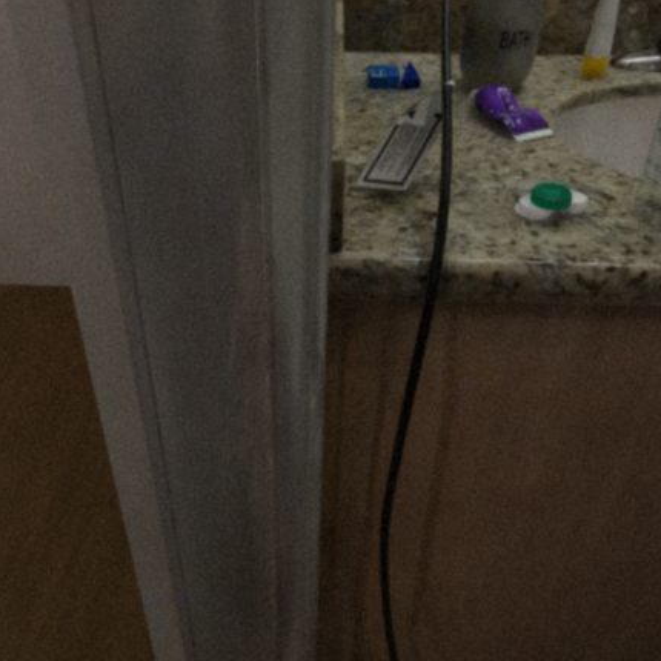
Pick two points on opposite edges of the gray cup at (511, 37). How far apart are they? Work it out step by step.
Physical size ≈ 8.3 cm
Endpoints: (464, 31), (537, 41)
Apparent size = √((537 - 464)² + (41 - 31)²) = 74 px
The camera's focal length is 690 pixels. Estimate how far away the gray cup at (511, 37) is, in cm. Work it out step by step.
Distance from the camera = focal length · physical size / apparent size = 690 · 8.3 / 74 = 77.4 cm
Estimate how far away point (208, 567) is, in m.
0.67
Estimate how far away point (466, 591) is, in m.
0.79
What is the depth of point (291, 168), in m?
0.42
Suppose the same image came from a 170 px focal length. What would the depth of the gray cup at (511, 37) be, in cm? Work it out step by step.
Distance from the camera = focal length · physical size / apparent size = 170 · 8.3 / 74 = 19.1 cm
